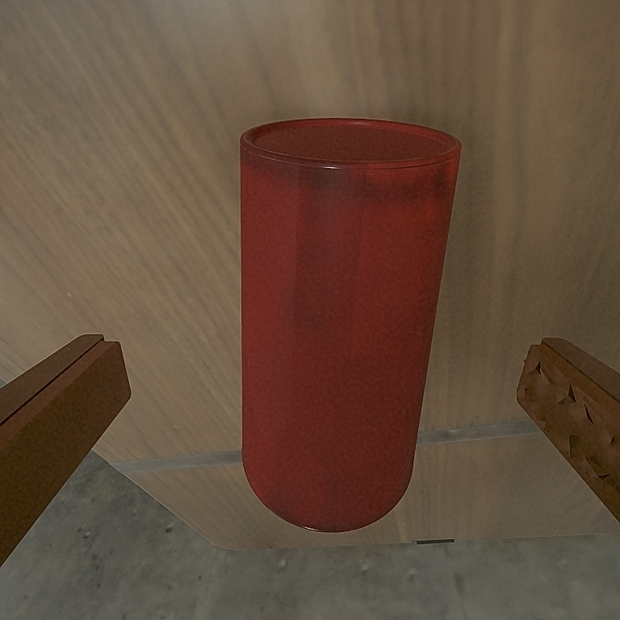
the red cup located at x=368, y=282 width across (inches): 2
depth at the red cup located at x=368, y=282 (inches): 3
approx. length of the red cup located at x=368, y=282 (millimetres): 145
